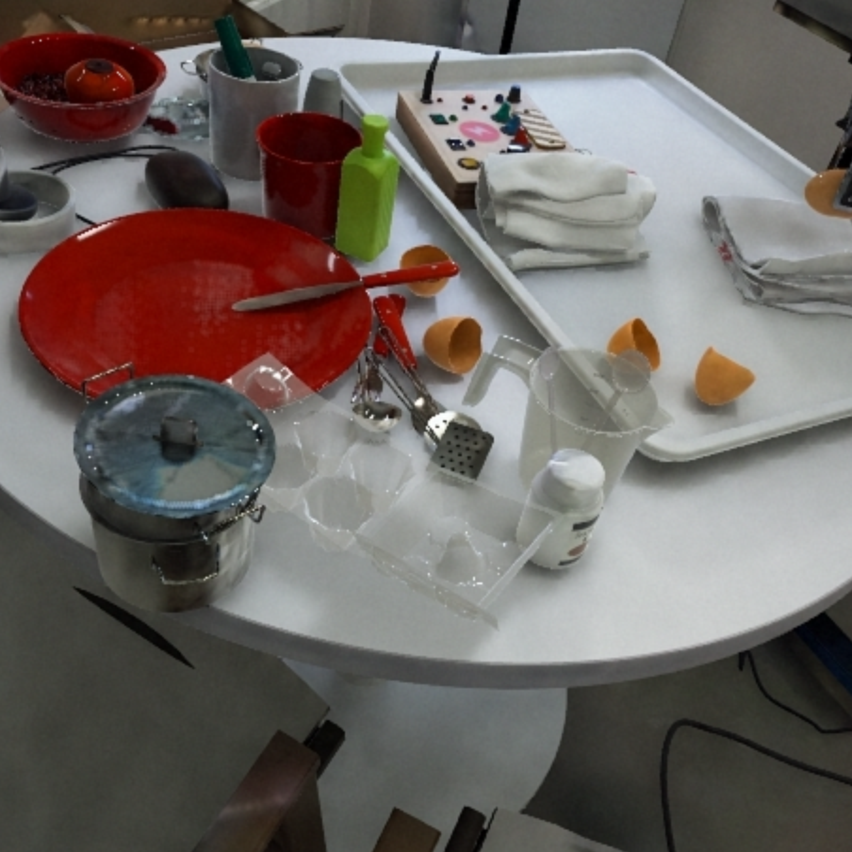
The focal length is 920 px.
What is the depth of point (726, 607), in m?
0.578
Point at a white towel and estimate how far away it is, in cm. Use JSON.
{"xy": [530, 223], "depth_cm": 80.4}
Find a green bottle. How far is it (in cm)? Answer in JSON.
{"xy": [359, 178], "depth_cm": 75.2}
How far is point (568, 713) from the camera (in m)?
1.337
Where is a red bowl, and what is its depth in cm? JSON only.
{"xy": [48, 48], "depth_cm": 91.7}
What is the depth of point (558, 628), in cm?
54.9
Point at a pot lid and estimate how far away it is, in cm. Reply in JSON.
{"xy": [149, 462], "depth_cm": 47.1}
